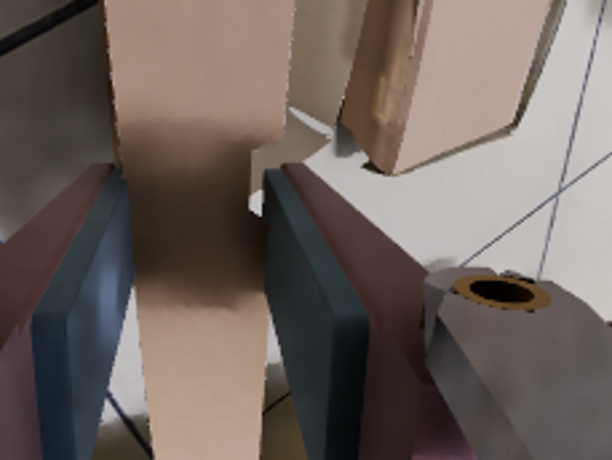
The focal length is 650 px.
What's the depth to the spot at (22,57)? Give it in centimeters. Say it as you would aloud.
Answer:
Twenty-two centimetres
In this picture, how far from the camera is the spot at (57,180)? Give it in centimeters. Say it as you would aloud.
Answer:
Twenty-six centimetres
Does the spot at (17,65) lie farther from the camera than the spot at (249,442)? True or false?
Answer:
True
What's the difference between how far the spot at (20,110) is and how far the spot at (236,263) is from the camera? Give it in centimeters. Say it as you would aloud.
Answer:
Twelve centimetres
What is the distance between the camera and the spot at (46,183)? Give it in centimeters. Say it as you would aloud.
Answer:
Twenty-six centimetres
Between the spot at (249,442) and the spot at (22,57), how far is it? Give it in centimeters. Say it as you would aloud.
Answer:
Sixteen centimetres
